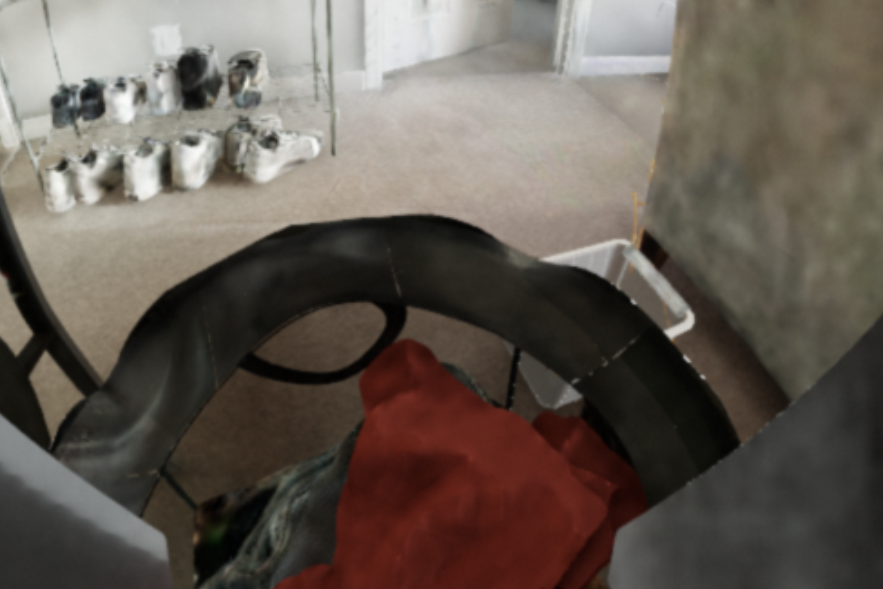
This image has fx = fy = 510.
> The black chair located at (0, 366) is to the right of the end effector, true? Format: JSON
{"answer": false}
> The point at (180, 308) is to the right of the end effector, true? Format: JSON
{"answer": false}
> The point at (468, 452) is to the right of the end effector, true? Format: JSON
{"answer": true}
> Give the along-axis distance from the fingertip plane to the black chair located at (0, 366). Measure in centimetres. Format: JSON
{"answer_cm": 26.0}
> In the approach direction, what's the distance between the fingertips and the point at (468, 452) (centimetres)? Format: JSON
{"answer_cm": 16.3}
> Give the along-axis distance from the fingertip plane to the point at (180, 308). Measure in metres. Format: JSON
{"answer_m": 0.202}
